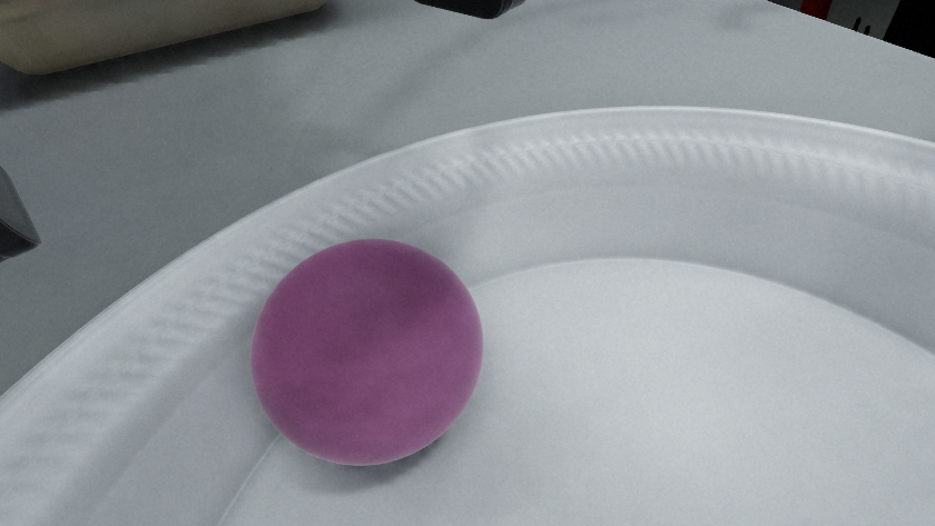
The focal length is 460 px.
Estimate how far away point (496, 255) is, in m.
0.120
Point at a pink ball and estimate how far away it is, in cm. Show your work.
Location: (338, 316)
Endpoints: (250, 352), (482, 352)
Size in the image = 482 - 250 = 232 px
Actual size: about 3.6 cm
Distance = focal length * actual size / size in the image = 460 * 3.6 / 232 = 7.1 cm
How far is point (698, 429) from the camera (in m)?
0.089
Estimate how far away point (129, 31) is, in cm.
26.0
